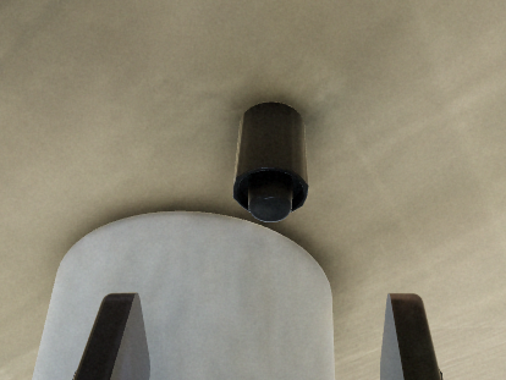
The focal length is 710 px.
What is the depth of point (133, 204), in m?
0.204
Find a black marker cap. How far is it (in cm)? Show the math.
Pixel: (260, 152)
Edges: (271, 101), (271, 222)
Apparent size = 222 - 101 = 121 px
Real size ≈ 3.0 cm
Depth = focal length · real size / apparent size = 710 · 3.0 / 121 = 17.6 cm
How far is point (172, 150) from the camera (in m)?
0.186
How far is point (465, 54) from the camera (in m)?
0.161
